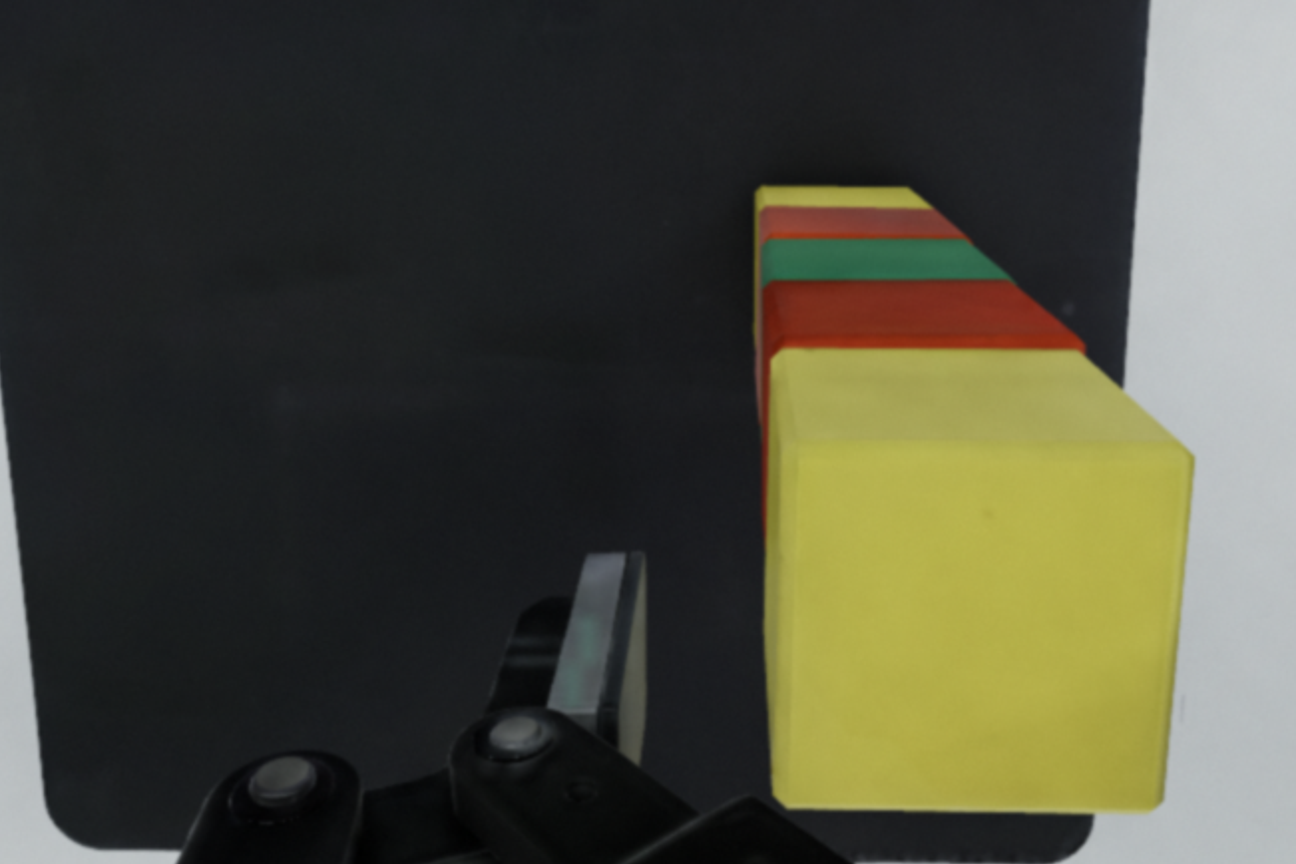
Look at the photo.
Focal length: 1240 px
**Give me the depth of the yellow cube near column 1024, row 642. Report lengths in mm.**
The distance from the camera to the yellow cube near column 1024, row 642 is 152 millimeters.

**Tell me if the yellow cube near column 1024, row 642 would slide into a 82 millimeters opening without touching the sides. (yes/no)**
Yes.

